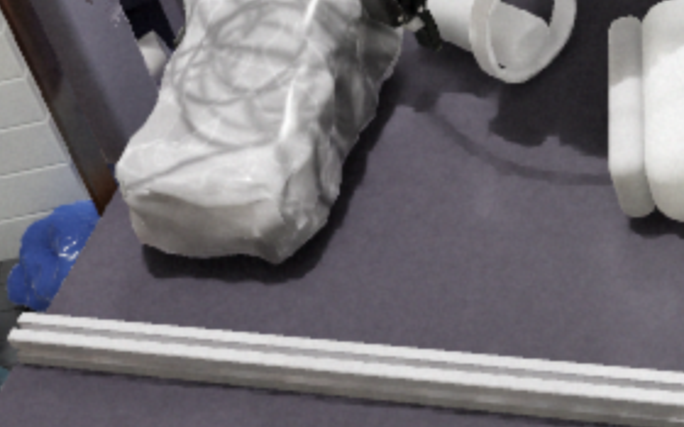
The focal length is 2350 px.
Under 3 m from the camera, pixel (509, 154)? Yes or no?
Yes
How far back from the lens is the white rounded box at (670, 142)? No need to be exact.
1.5 m
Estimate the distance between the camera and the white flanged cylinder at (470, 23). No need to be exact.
1.6 m
